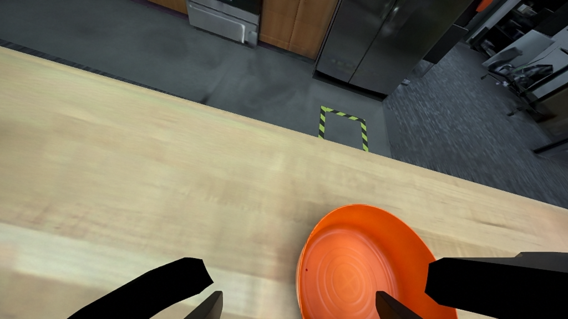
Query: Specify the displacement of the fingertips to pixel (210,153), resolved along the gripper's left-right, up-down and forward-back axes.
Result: left: 9.2 centimetres; up: 8.3 centimetres; forward: 10.3 centimetres
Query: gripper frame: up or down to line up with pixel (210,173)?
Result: up
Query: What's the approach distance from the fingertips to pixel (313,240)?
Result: ~7.1 centimetres
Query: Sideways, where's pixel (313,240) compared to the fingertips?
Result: right: 1.9 centimetres
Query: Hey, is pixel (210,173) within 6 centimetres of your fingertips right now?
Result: no
